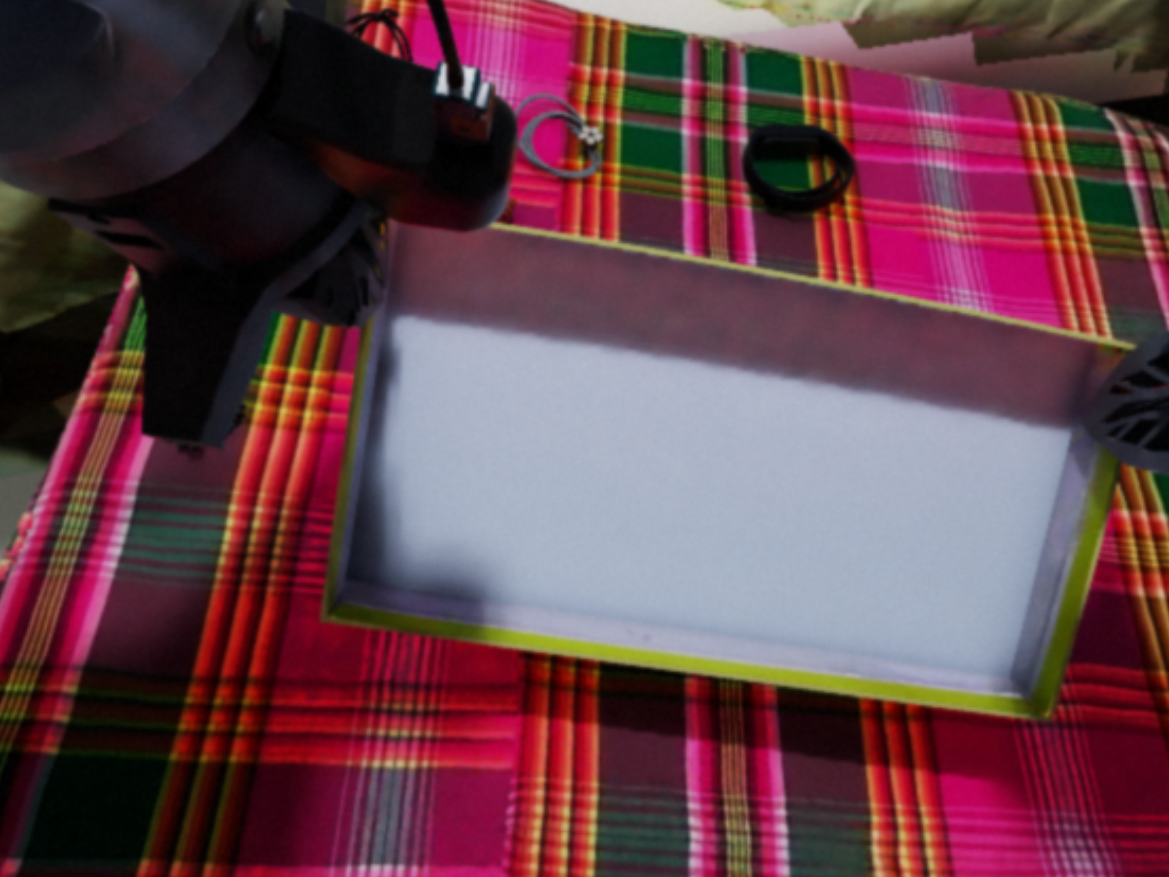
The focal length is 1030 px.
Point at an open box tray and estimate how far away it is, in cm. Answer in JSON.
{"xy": [494, 376], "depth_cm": 40.0}
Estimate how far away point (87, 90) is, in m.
0.174
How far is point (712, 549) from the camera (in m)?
0.416
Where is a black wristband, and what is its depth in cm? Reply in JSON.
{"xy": [822, 138], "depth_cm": 61.8}
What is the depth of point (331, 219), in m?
0.262
